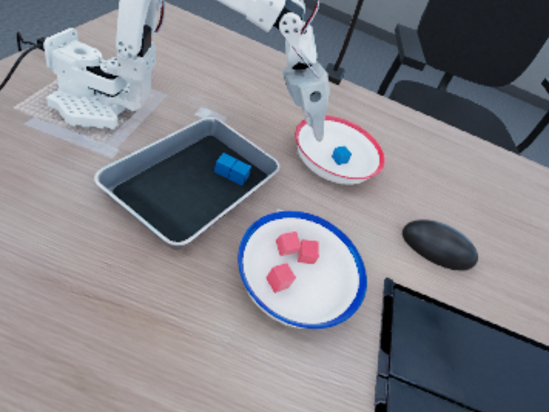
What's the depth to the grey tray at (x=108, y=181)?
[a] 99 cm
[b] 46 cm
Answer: b
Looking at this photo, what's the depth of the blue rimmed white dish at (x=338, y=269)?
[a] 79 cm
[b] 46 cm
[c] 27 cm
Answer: b
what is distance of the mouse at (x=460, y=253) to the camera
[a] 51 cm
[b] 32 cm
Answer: a
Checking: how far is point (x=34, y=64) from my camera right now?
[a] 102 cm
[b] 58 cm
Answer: b
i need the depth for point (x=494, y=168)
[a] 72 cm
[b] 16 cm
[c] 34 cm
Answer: a
